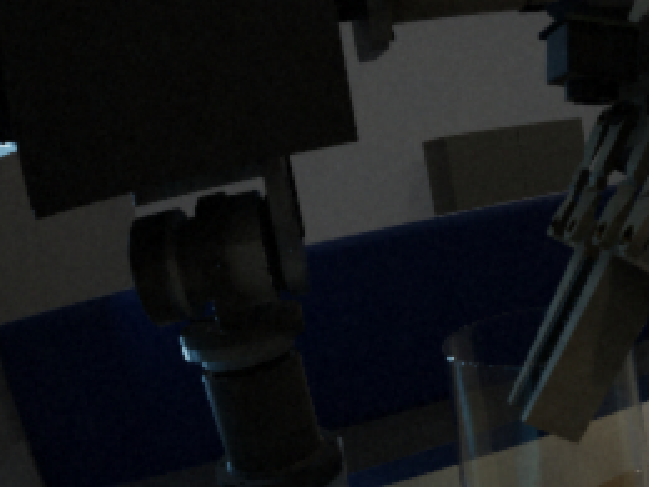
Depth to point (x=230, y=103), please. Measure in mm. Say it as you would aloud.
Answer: four hundred ninety-six millimetres
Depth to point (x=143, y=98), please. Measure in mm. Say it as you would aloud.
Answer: four hundred ninety-three millimetres
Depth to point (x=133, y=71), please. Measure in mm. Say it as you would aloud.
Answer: four hundred eighty-nine millimetres
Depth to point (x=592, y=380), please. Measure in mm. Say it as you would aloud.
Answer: one hundred seventy-five millimetres
